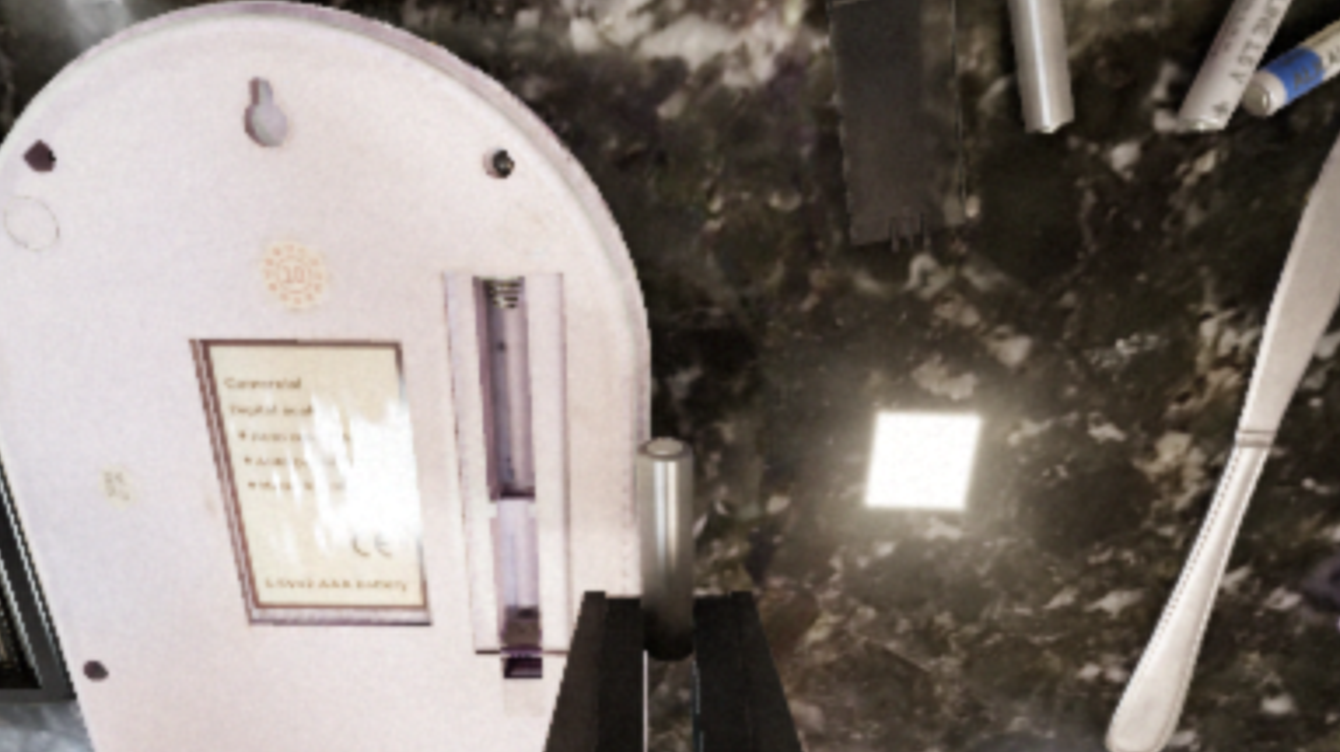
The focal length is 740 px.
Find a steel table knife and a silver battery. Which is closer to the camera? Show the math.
Steel table knife: pixel (1317, 274), depth: about 19.3 cm
Silver battery: pixel (666, 526), depth: about 13.2 cm
Comparison: 13.2 < 19.3
Closer: silver battery
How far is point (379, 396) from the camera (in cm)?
17.2
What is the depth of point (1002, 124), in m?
0.183
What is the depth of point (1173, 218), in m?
0.191
